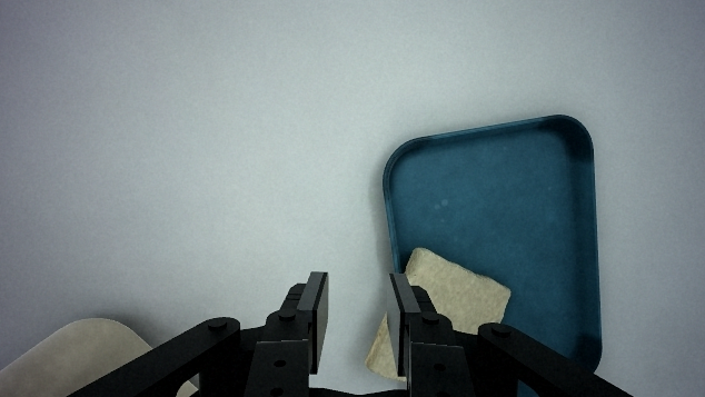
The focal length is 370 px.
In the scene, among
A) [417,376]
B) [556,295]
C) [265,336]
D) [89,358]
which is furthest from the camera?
[556,295]

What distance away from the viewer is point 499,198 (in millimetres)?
301

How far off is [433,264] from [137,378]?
0.22 metres

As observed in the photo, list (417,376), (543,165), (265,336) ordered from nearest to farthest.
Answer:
(417,376), (265,336), (543,165)

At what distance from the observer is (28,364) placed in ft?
0.63

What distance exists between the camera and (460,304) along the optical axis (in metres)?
0.28

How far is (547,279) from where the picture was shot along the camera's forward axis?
1.049 ft

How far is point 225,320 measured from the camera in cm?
10.4

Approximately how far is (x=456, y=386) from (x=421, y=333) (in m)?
0.03

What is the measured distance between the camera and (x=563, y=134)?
11.75 inches

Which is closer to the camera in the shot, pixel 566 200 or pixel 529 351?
pixel 529 351

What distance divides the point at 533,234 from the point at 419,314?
23.6cm

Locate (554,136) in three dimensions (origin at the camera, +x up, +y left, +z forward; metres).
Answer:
(0.050, -0.162, 0.300)

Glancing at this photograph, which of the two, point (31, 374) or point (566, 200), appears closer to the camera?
point (31, 374)

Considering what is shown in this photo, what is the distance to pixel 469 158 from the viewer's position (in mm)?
292

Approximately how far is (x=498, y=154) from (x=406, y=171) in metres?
0.08

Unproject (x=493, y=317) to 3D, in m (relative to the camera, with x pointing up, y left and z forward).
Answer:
(-0.094, -0.112, 0.297)

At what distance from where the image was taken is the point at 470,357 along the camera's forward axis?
0.10 meters

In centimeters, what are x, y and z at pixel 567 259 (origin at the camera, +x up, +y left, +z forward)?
(-5.2, -18.4, 32.0)

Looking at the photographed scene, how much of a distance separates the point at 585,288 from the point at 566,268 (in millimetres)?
22

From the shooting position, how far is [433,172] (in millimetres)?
289

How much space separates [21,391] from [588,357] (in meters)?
0.39

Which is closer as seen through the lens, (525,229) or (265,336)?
(265,336)
